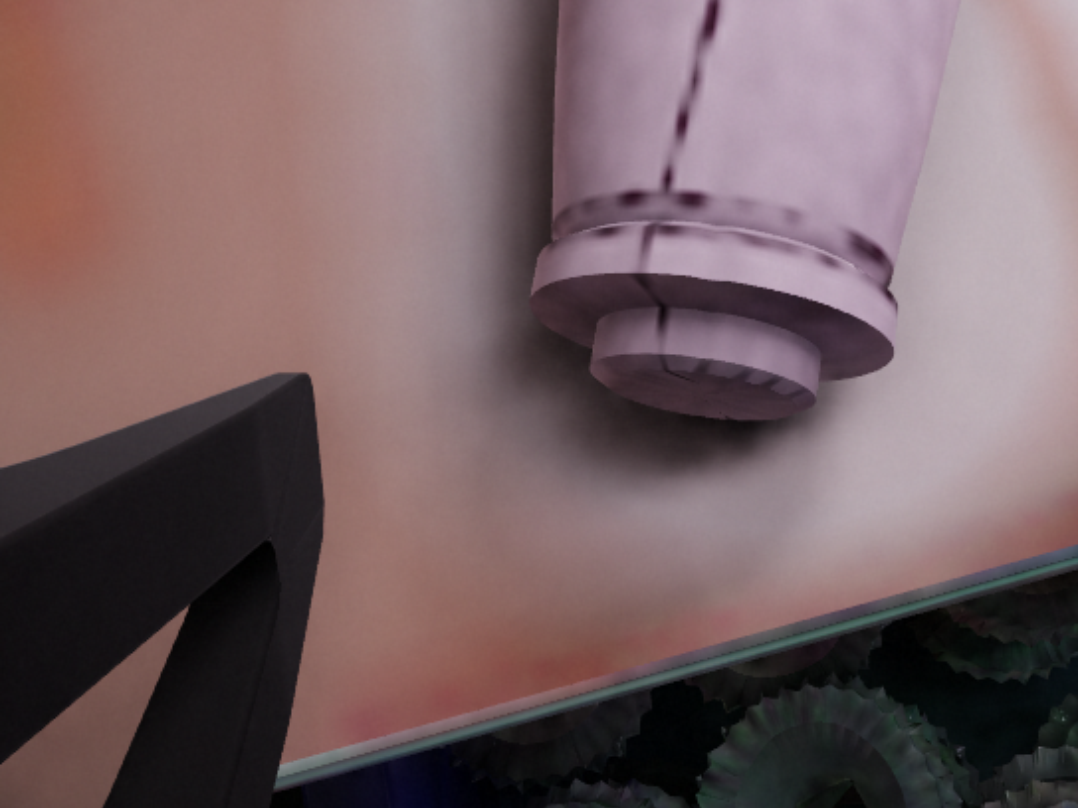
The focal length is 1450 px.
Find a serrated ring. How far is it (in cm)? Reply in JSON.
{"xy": [847, 737], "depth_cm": 36.1}
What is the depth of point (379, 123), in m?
0.185
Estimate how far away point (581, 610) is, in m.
0.157
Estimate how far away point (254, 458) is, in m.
0.096
